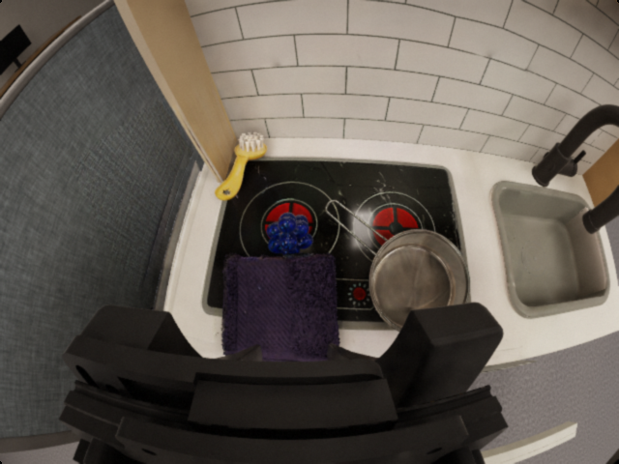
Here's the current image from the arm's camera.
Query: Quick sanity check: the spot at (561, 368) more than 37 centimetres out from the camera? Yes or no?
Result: Yes.
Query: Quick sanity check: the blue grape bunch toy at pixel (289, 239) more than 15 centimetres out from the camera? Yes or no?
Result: Yes.
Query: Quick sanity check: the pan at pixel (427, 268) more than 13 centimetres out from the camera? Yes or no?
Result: Yes.
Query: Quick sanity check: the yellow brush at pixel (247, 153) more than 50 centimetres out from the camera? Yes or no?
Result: No.
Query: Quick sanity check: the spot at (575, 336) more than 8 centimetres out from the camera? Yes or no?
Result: Yes.
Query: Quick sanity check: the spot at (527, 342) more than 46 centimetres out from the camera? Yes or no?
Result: No.
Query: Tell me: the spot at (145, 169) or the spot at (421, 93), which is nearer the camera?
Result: The spot at (421, 93).
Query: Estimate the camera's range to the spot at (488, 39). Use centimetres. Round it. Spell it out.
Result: Sixteen centimetres.
